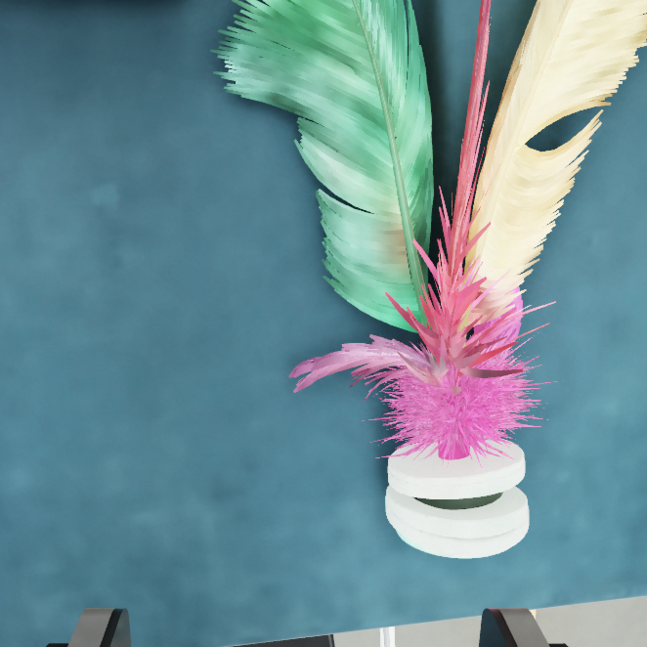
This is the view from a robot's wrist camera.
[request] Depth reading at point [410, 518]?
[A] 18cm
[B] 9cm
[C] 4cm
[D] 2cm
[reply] A
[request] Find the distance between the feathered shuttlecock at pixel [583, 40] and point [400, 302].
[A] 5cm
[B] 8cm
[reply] B
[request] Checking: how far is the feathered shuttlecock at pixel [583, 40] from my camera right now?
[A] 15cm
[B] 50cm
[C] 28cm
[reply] A
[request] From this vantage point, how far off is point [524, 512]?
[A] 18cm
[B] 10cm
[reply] A
